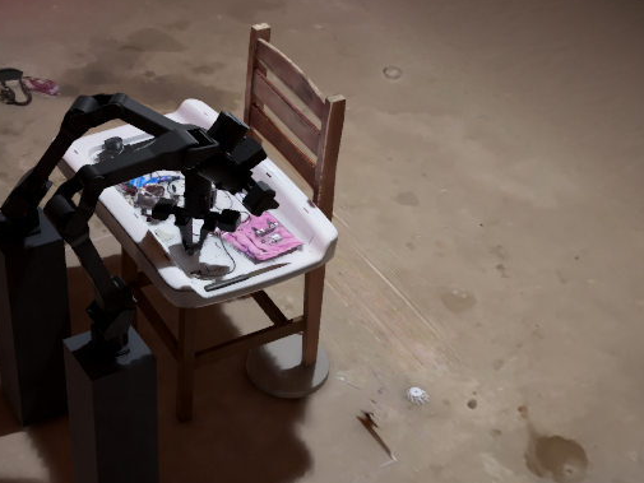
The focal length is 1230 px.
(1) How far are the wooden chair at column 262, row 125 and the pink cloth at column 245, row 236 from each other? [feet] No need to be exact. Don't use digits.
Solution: One foot
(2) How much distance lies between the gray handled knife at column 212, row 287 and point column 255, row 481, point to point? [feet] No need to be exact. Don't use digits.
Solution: Two feet
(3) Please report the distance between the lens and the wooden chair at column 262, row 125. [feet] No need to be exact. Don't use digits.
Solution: Ten feet
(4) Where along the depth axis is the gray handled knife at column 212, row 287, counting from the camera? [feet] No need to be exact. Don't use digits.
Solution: Nine feet
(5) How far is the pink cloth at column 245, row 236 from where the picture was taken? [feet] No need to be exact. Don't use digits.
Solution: Nine feet
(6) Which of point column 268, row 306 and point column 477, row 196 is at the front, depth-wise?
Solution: Point column 268, row 306
